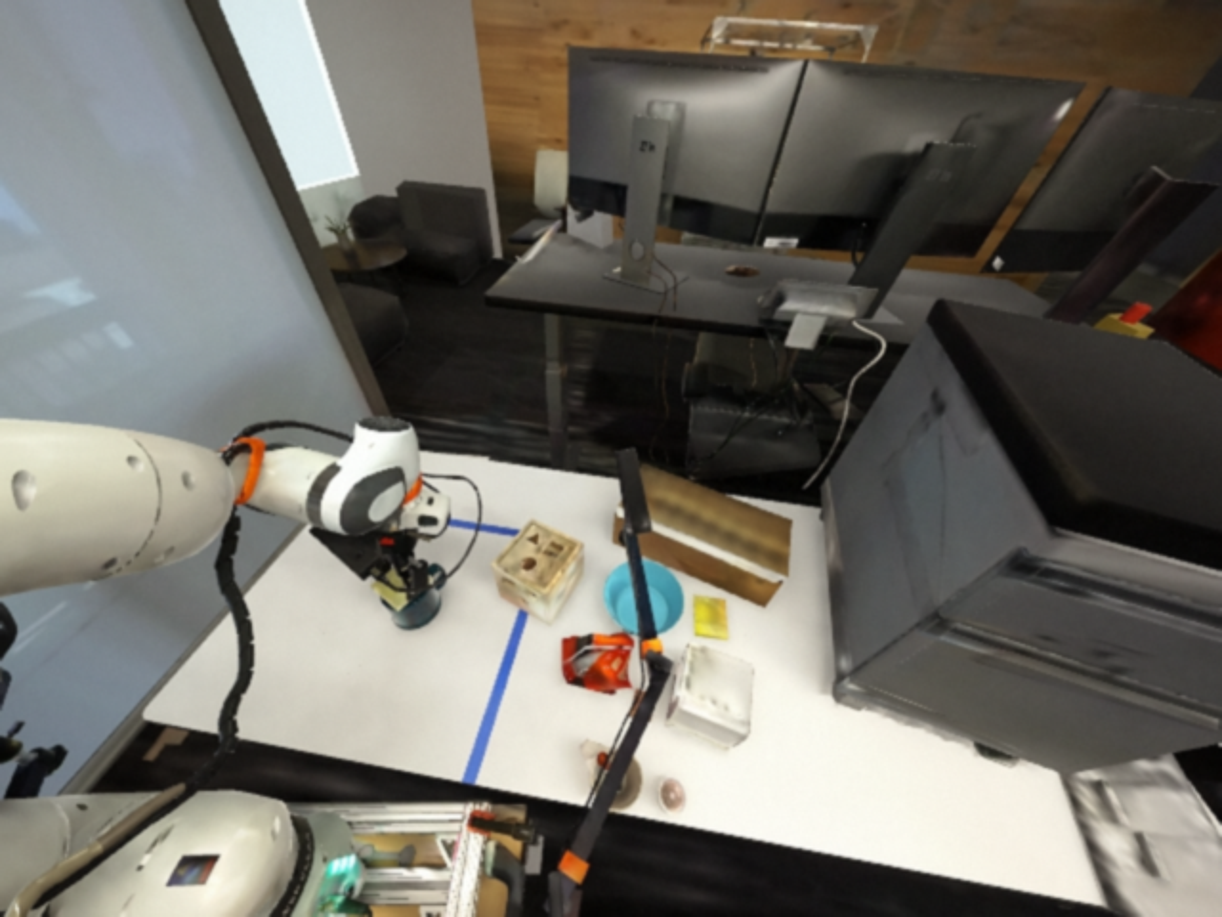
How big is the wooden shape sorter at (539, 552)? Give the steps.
Physical span: about 10.9 cm
Edge pixels: (523, 576), (551, 535)
Apparent span = sqrt((551 - 523)^2 + (576 - 535)^2) = 50 px
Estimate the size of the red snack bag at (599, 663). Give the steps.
Physical span: about 13.2 cm
Edge pixels: (561, 663), (628, 663)
Apparent span = 628 - 561 = 67 px
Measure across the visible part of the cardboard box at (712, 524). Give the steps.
Physical span: about 22.0 cm
Edge pixels: (693, 576), (724, 495)
Apparent span = sqrt((724 - 693)^2 + (576 - 495)^2) = 87 px
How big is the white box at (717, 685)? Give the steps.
Physical span: about 16.7 cm
Edge pixels: (697, 740), (729, 655)
Apparent span = sqrt((729 - 697)^2 + (740 - 655)^2) = 91 px
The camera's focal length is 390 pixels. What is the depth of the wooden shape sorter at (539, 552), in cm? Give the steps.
Distance = focal length * physical span / apparent span = 390 * 10.9 / 50 = 85.0 cm
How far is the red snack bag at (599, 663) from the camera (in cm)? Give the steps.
Distance = focal length * physical span / apparent span = 390 * 13.2 / 67 = 76.8 cm
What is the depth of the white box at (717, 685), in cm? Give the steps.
Distance = focal length * physical span / apparent span = 390 * 16.7 / 91 = 71.6 cm
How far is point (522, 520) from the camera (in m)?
1.070
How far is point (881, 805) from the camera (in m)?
0.679
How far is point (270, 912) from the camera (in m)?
0.453
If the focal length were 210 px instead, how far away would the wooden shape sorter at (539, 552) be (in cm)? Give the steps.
Distance = focal length * physical span / apparent span = 210 * 10.9 / 50 = 45.8 cm
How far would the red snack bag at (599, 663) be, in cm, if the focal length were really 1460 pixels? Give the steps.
Distance = focal length * physical span / apparent span = 1460 * 13.2 / 67 = 287.6 cm
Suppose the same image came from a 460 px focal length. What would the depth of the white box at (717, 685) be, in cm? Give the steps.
Distance = focal length * physical span / apparent span = 460 * 16.7 / 91 = 84.4 cm
